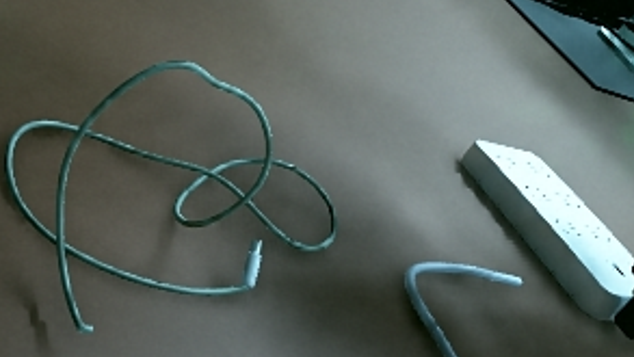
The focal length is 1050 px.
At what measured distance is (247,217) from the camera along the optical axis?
63.0 centimetres

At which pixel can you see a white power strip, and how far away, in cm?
[591,280], 78.0 cm

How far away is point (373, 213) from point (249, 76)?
151 mm

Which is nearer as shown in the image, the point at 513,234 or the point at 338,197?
the point at 338,197

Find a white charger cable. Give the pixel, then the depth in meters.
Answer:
[143, 74], 0.452 meters

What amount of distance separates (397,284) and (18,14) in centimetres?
29.9

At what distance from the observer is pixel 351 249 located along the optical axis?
2.195 ft

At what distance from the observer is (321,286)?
0.614 metres

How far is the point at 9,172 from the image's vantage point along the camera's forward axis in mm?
525

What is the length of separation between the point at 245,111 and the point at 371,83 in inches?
8.25

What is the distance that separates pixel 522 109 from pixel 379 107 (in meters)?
0.269

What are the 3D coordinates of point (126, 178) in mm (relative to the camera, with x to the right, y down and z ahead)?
(-108, 0, 591)

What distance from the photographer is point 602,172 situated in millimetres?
1087

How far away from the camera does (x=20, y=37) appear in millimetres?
652

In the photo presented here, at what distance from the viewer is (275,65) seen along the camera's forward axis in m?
0.841

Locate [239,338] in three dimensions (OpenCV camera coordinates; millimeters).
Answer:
(-40, 81, 530)

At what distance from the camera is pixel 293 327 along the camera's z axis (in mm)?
564
